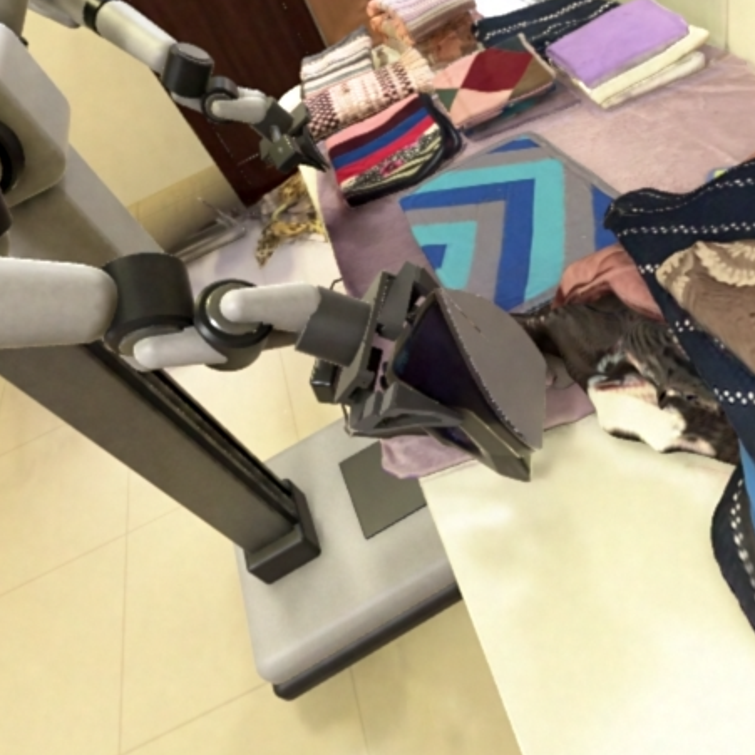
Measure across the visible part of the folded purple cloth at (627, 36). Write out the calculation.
Real span ≈ 20.1 cm
Edge pixels: (566, 70), (673, 11)
Span in the image = √((673 - 566)² + (70 - 11)²) = 122 px
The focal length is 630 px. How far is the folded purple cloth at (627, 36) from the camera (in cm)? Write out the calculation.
Depth = focal length · real span / span in the image = 630 · 20.1 / 122 = 103.8 cm
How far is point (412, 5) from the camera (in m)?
1.327
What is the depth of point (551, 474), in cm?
67.0
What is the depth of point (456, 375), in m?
0.479
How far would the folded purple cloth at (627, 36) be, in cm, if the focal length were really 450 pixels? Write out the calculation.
Depth = focal length · real span / span in the image = 450 · 20.1 / 122 = 74.1 cm
